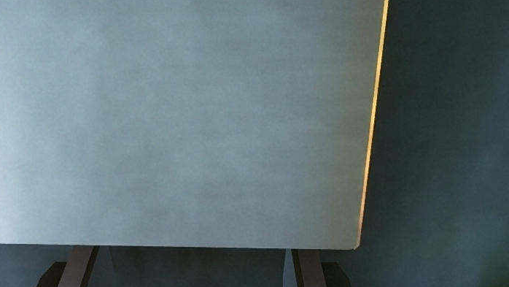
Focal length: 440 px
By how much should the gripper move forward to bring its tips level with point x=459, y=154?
1.2 inches
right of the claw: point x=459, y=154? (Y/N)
Y
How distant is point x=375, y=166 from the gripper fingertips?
2.4 inches
